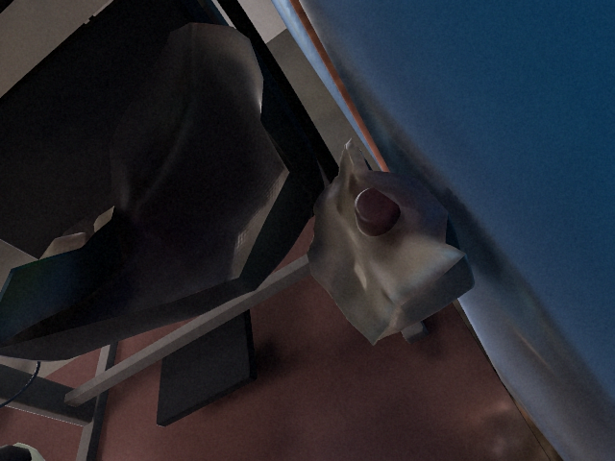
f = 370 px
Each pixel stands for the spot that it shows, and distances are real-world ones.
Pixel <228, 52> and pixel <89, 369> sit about 54 inches from each other.
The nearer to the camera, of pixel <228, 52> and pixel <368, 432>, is pixel <228, 52>.
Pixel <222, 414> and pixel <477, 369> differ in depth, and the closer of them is pixel <477, 369>.
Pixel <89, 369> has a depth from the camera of 50 inches.
